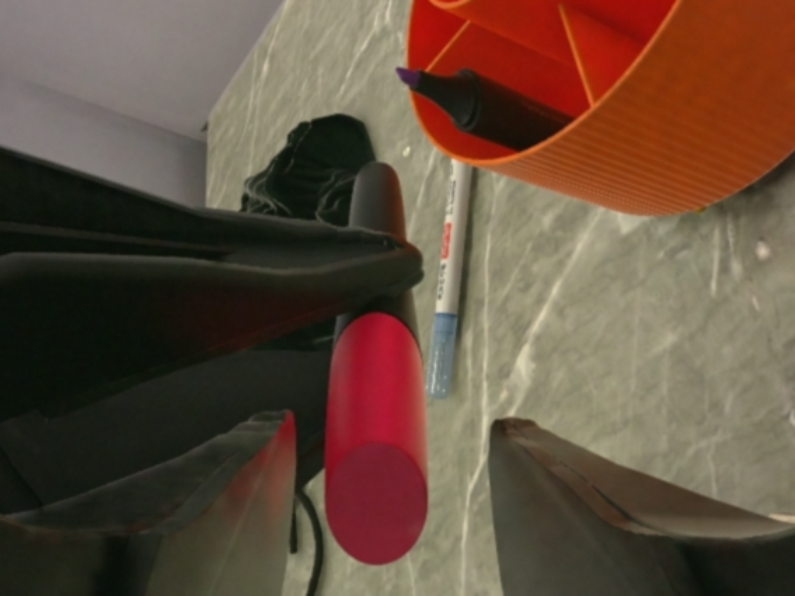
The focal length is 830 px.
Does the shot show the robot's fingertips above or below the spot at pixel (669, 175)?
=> Below.
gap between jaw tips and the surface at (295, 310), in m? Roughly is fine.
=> Approx. 0.02 meters.
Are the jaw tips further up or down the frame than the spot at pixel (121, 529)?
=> Up.
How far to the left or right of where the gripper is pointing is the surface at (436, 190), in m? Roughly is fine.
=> Right by 0.03 meters.
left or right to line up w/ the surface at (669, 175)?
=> Right.
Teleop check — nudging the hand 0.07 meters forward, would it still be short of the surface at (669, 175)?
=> Yes.
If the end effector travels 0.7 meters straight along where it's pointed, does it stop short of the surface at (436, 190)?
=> No.
